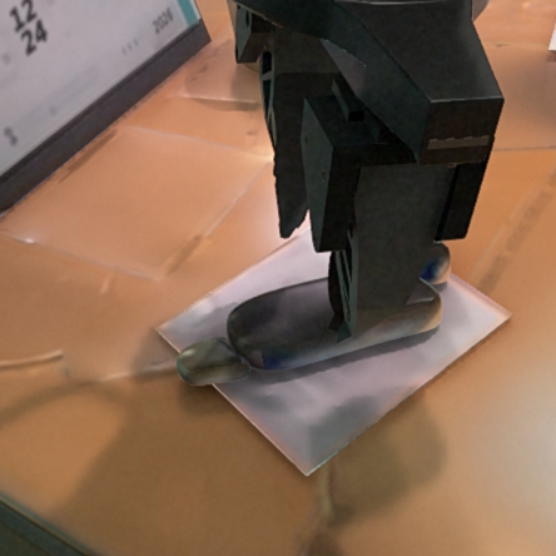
| depth order pixel (x=418, y=272) vs pixel (x=448, y=150) - farther | pixel (x=418, y=272) |
| 3D distance between pixel (x=41, y=134) and pixel (x=14, y=38) (centimetres) | 5.1 |
| camera-nearest of pixel (x=273, y=252) and pixel (x=184, y=43) | pixel (x=273, y=252) |
| straight-line distance pixel (x=332, y=228) to pixel (x=418, y=272) (centimetres) | 3.6 |
